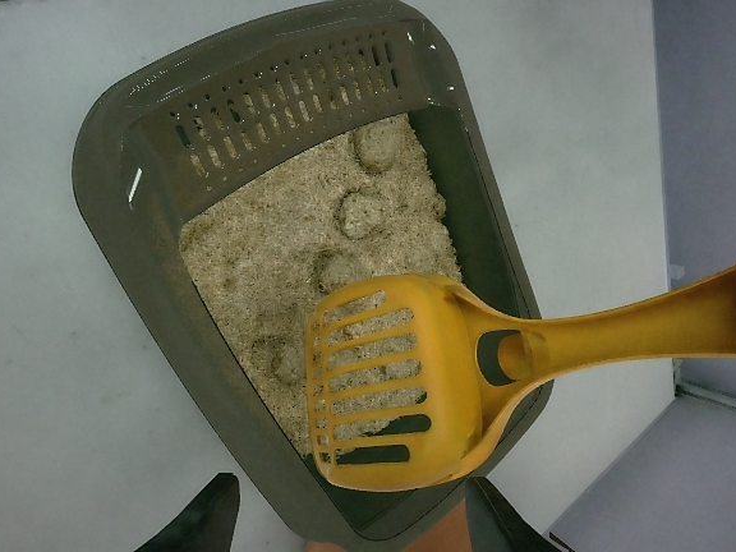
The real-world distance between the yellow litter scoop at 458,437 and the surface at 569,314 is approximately 17.4 inches.
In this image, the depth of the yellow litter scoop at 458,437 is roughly 7.0 inches.
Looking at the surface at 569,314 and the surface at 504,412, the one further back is the surface at 569,314.
